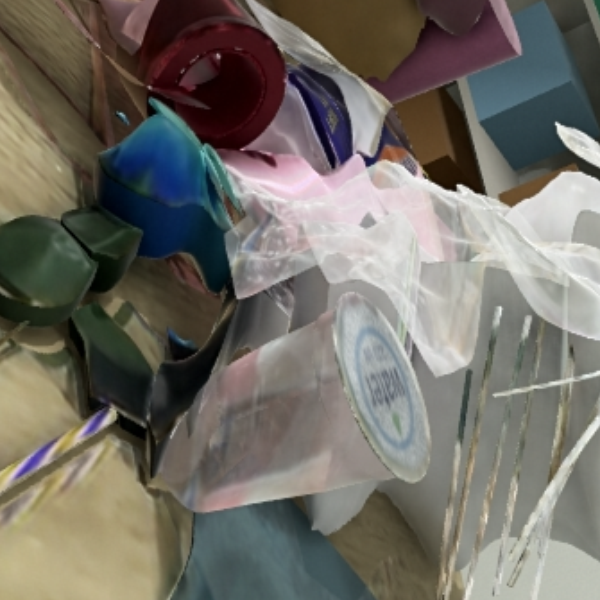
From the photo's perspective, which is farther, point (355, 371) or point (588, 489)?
point (588, 489)

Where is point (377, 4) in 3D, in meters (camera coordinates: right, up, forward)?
(0.050, 0.196, 0.655)

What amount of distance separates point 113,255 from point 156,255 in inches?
1.23

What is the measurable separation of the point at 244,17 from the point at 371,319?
0.142 meters

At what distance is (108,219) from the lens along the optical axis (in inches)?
14.72

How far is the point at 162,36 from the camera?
397mm

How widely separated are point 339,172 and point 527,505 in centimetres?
18.6

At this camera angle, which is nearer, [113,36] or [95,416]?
[95,416]

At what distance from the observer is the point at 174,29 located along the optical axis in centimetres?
39.5

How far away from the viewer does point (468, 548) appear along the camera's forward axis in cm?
53.1

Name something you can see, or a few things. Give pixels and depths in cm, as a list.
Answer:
- blue artificial flower [142, 190]: 37.0 cm
- dark green leaves [34, 262]: 32.5 cm
- translucent plastic tub [230, 445]: 34.3 cm

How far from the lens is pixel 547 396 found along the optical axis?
439 millimetres

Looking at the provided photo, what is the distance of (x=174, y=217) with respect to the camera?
0.378 m

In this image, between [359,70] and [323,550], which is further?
[359,70]

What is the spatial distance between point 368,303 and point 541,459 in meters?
0.146

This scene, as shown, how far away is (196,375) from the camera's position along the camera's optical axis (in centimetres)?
36.5

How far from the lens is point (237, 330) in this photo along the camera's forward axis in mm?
392

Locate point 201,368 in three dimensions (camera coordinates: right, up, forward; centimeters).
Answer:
(-3.7, -2.6, 36.6)
